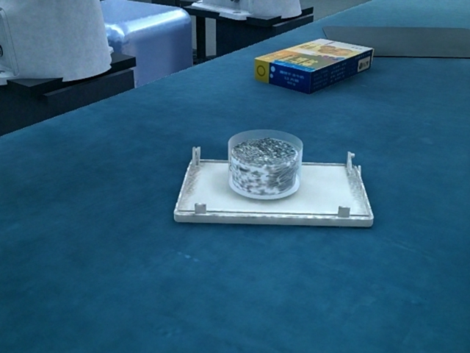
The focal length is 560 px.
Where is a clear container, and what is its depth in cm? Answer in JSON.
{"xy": [244, 176], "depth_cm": 41.1}
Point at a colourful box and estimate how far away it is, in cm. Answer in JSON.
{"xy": [326, 68], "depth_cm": 67.0}
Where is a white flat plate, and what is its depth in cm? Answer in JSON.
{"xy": [209, 201], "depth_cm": 42.0}
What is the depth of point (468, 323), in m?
0.307
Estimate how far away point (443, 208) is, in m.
0.421
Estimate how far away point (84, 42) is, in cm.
68.6
